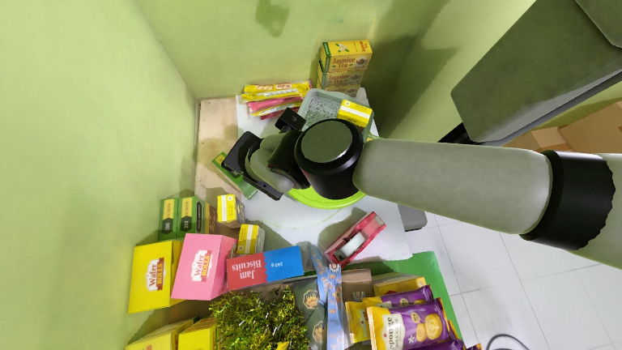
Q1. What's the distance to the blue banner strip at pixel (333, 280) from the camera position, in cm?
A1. 48.7 cm

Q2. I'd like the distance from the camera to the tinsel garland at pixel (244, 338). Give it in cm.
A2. 35.6 cm

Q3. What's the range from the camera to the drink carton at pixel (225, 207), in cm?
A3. 51.2 cm

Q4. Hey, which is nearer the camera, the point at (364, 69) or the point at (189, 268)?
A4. the point at (189, 268)

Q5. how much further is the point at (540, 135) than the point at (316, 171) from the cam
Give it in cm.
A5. 121.8 cm

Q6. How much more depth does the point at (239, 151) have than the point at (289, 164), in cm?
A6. 10.6 cm

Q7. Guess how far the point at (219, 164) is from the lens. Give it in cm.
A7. 52.6 cm

